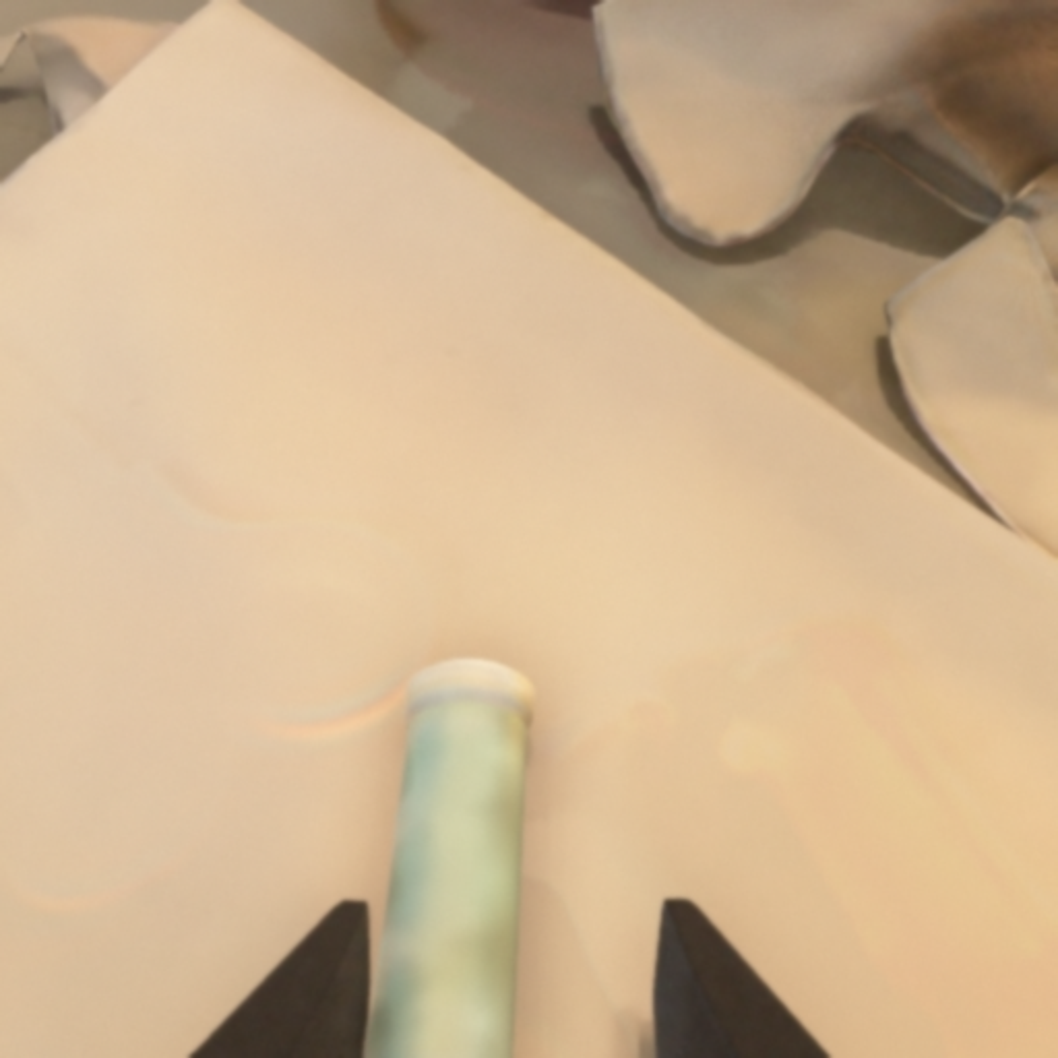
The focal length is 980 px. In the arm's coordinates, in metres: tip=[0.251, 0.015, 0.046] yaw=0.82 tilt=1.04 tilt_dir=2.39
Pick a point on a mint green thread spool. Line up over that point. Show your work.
Mint green thread spool: pixel (472, 852)
Spot straight below the gripper: (511, 967)
Error right in the image ≈ -0.004 m
Error up in the image ≈ 0.011 m
Image right, in the arm's axes = (cos(yaw), sin(yaw)) = (cos(0.82), sin(0.82)) = (0.682, 0.731)
Image up, in the arm's axes = (-sin(yaw), cos(yaw)) = (-0.731, 0.682)
Move = error right * image right + error up * image up = -0.004 * (0.682, 0.731) + 0.011 * (-0.731, 0.682) = (-0.011, 0.005) m
New position = tip + move = (0.251, 0.015) + (-0.011, 0.005) = (0.240, 0.020) m
Distance to move = sqrt((-0.011)^2 + 0.005^2) = 0.012 m
Lined up already (within 0.02 m)? 0.012 < 0.02, so yes
